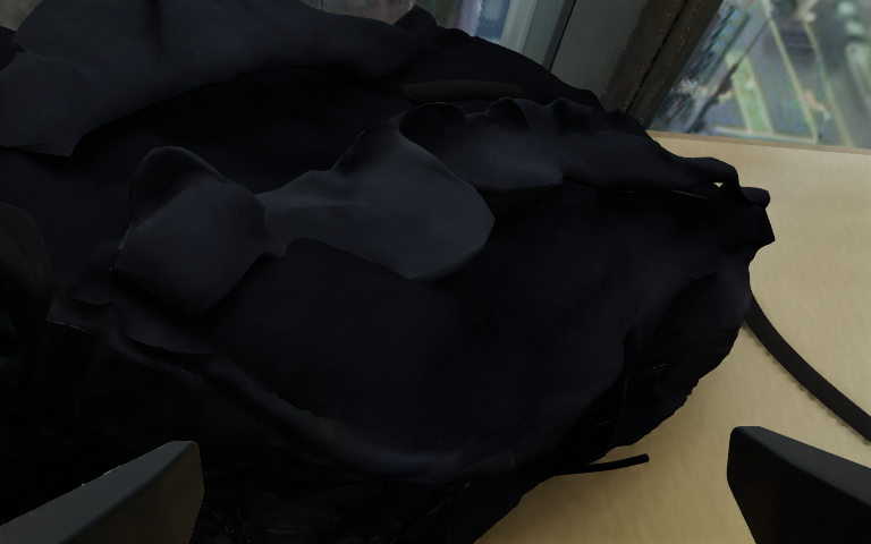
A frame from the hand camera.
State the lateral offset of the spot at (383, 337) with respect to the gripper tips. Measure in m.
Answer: 0.019 meters to the left
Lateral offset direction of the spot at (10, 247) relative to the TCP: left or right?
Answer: left
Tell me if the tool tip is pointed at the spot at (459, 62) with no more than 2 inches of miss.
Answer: no
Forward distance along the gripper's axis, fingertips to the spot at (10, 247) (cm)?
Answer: about 7.9 centimeters
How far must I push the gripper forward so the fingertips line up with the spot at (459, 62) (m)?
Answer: about 0.390 meters
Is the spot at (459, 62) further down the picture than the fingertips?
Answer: no
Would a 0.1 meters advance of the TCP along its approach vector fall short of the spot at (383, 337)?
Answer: no
